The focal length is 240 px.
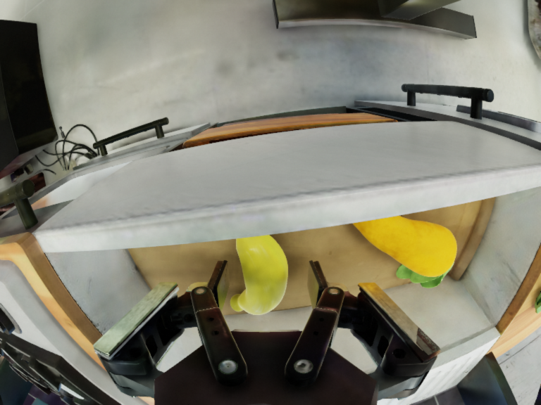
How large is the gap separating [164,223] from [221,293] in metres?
0.075

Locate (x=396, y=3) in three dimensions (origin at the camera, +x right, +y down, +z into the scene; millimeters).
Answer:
(266, -422, 339)

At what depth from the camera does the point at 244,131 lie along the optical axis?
30.0 centimetres

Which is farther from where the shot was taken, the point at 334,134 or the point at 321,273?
the point at 334,134

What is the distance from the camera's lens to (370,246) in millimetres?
181

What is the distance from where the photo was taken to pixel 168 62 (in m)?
0.522

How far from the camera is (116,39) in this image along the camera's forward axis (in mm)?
475

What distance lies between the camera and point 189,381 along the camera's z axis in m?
0.066

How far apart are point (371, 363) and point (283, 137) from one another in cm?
20.1

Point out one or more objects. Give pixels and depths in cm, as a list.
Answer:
- drawer (113, 154): 43.2 cm
- carrot plush (411, 247): 14.3 cm
- yellow banana (256, 299): 15.7 cm

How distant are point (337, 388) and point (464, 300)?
21.7 centimetres

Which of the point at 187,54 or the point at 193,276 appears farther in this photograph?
the point at 187,54

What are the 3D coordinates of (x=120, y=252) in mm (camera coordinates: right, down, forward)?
(-121, 41, 167)

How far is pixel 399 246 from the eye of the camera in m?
0.145

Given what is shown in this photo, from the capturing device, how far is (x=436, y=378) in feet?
0.477

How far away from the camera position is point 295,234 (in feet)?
0.559

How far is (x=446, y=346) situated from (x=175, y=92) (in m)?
0.713

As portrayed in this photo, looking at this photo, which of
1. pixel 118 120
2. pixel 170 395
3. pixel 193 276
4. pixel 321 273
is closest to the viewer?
pixel 170 395
